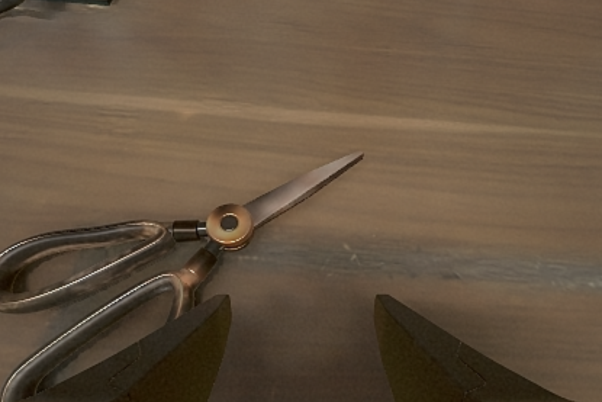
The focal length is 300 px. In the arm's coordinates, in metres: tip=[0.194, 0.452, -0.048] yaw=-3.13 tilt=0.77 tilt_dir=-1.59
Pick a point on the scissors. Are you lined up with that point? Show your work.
Scissors: at (218, 230)
Spot straight below the gripper: (302, 326)
Error right in the picture: about -0.042 m
Error up in the picture: about 0.045 m
Picture right, in the arm's axes = (cos(yaw), sin(yaw)) = (cos(-3.13), sin(-3.13)) = (-1.000, -0.012)
Picture up, in the arm's axes = (-sin(yaw), cos(yaw)) = (0.012, -1.000)
Move = error right * picture right + error up * picture up = -0.042 * (-1.000, -0.012) + 0.045 * (0.012, -1.000) = (0.043, -0.044) m
Target = tip + move = (0.194, 0.452) + (0.043, -0.044) = (0.237, 0.408) m
Distance to move = sqrt(0.043^2 + (-0.044)^2) = 0.062 m
Lined up (within 0.02 m)? 0.062 >= 0.02, so no
